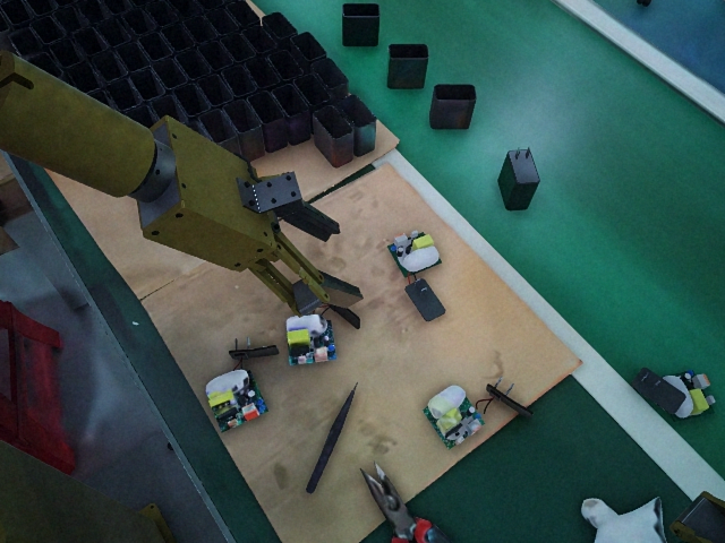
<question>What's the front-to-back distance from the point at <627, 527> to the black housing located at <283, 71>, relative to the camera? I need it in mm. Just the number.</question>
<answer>279</answer>
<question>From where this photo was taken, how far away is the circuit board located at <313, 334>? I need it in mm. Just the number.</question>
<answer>628</answer>
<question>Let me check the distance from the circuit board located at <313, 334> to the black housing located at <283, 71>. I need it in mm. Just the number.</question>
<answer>389</answer>
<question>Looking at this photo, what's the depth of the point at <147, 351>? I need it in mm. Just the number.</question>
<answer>631</answer>
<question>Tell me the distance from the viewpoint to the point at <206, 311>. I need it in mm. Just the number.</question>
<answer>652</answer>
